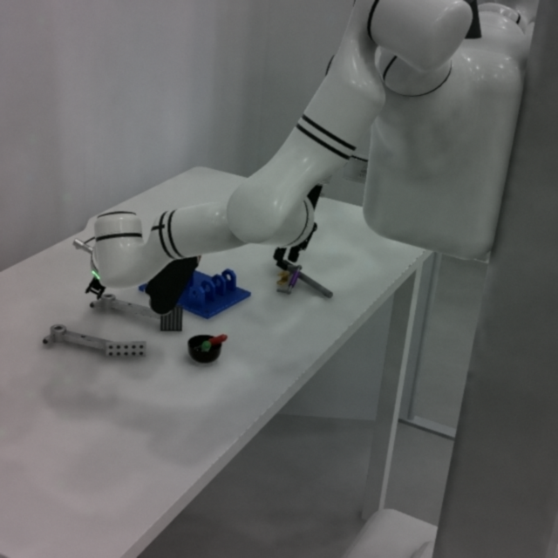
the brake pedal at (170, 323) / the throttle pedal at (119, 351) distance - 0.4 feet
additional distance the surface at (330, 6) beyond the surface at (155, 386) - 2.6 feet
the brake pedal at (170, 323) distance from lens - 4.8 feet
